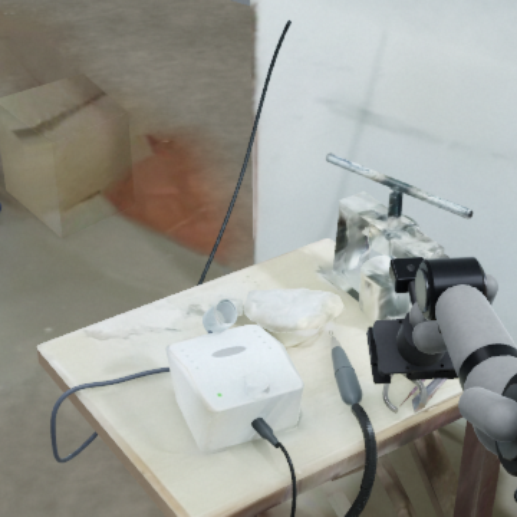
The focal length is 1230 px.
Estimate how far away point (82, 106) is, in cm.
301.9
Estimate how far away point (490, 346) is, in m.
1.129
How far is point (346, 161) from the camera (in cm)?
161.1
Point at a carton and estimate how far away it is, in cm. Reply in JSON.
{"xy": [76, 170], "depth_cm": 294.7}
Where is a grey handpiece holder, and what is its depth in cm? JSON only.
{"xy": [220, 322], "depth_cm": 146.7}
